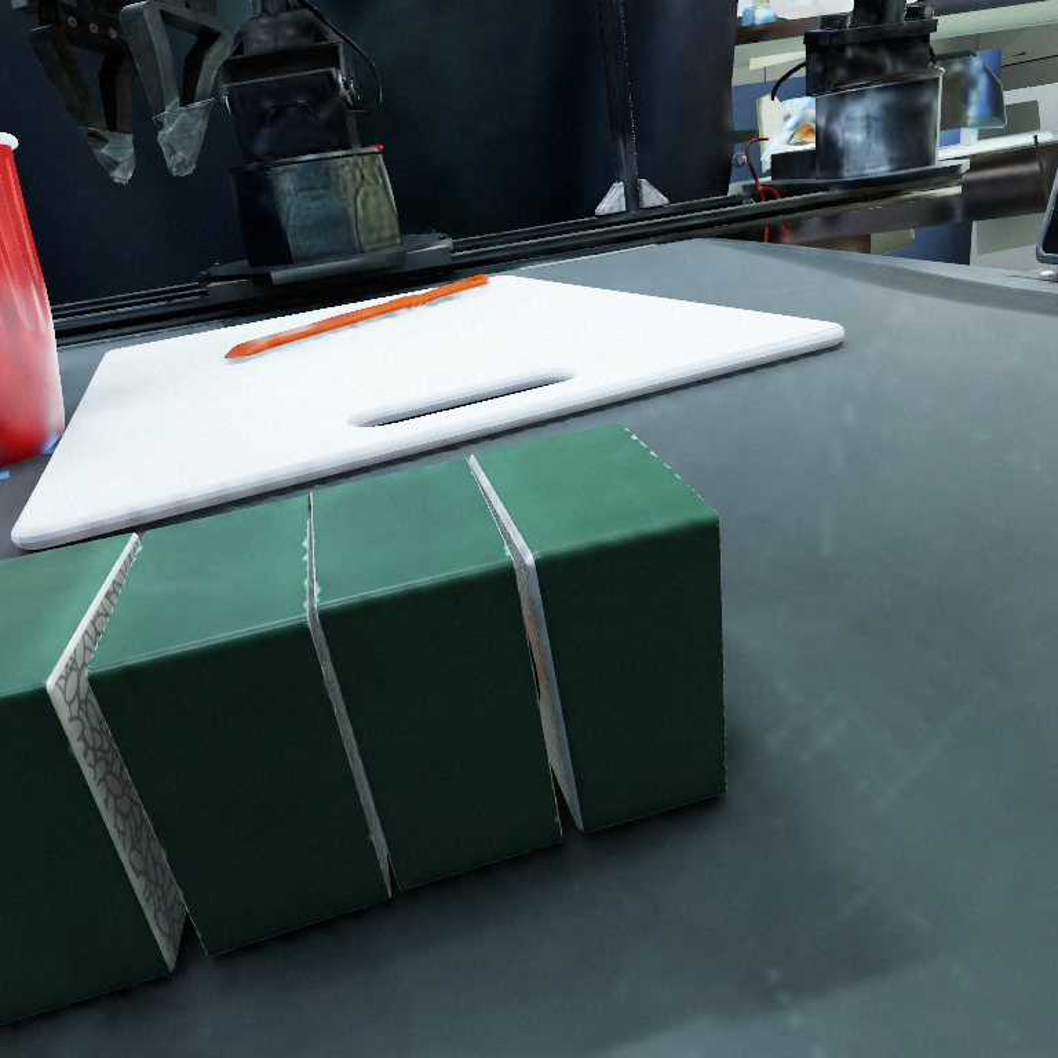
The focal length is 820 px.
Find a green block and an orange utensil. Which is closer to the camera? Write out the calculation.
Green block: at (462, 758), depth ≈ 9.0 cm
Orange utensil: at (358, 316), depth ≈ 46.7 cm
Comparison: 9.0 < 46.7
Closer: green block
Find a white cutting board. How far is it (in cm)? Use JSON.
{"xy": [292, 397], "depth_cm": 31.9}
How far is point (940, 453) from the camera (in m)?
0.194
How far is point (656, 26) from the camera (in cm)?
85.4
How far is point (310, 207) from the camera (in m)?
0.626
